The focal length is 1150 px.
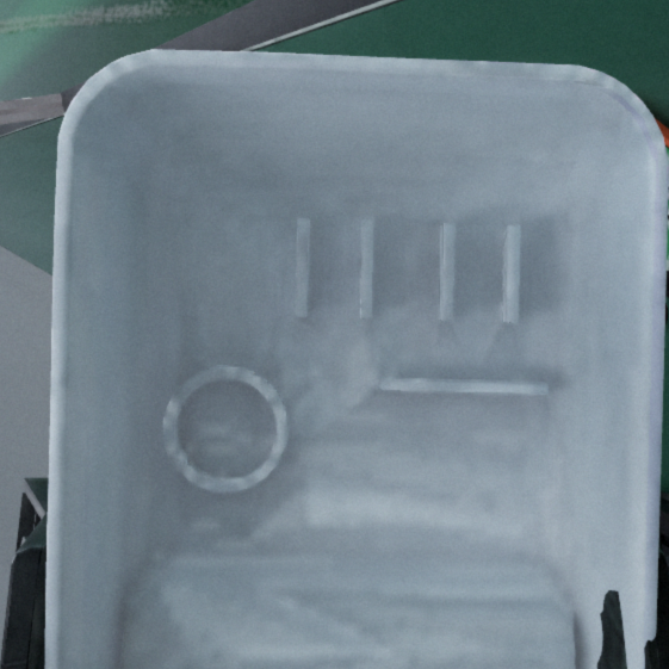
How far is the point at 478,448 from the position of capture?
0.145 metres

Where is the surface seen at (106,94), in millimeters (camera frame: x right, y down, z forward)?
(-24, -26, 123)

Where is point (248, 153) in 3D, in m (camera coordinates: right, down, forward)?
(-0.010, -0.022, 0.141)

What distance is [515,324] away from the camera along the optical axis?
0.144 m

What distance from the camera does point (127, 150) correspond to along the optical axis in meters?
0.135

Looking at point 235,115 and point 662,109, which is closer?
point 235,115

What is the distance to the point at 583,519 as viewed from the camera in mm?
139

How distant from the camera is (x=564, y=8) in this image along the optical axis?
56.0 centimetres

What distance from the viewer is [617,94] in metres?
0.120

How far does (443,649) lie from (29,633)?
0.048 metres

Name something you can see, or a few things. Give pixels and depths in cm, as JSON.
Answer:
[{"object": "white housing", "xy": [314, 298], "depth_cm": 14.4}]

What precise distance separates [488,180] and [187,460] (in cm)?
5.1

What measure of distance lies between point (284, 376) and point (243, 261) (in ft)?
0.050

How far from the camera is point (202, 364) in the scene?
0.474 ft

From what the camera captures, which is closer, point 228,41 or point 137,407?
point 137,407

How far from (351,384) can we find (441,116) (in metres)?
0.035

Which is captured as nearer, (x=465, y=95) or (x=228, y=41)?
(x=465, y=95)

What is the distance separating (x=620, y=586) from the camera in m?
0.129
